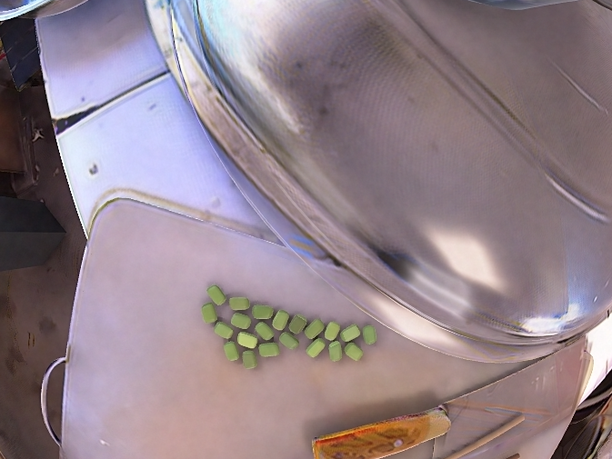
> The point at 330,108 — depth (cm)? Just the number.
15.3
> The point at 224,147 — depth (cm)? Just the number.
18.6
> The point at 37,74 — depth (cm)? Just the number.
47.0
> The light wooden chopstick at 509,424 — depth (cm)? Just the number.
20.8
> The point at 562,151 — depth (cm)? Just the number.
15.1
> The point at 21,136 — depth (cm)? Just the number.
71.6
